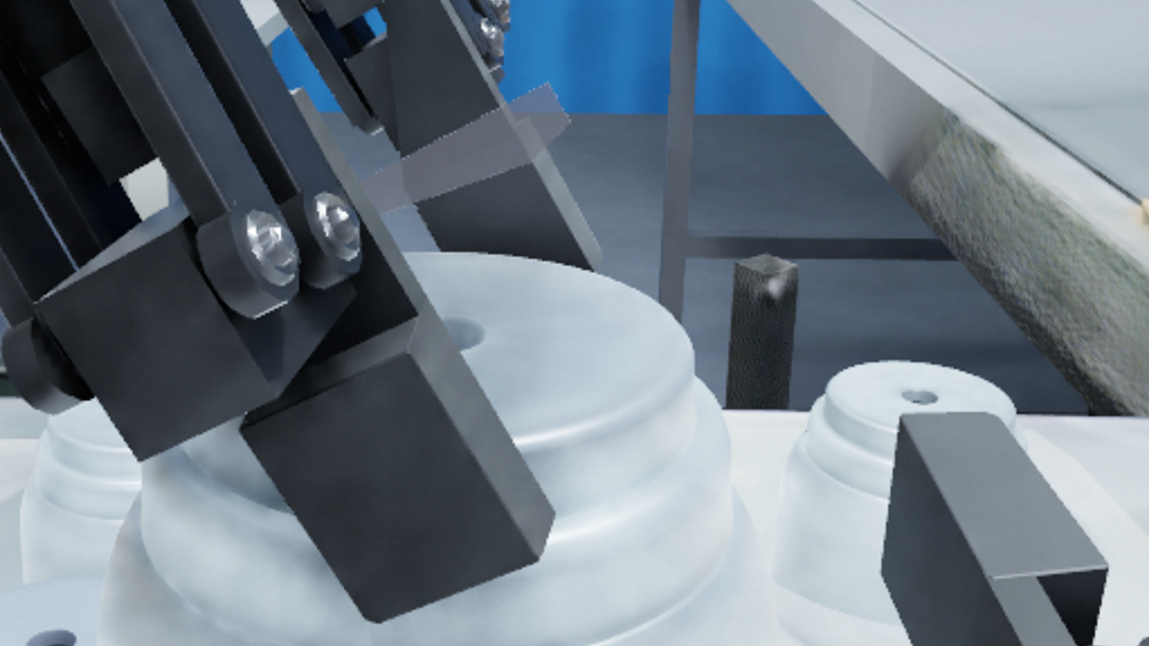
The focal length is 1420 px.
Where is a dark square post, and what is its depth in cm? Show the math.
Pixel: (754, 302)
Endpoints: (730, 330), (793, 335)
Span in the image = √((793 - 730)² + (335 - 330)²) = 63 px
True span ≈ 5.0 cm
Depth = focal length × true span / span in the image = 1420 × 5.0 / 63 = 112.7 cm
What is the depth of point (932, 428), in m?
0.105
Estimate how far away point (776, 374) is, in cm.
115.9
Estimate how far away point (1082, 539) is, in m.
0.092
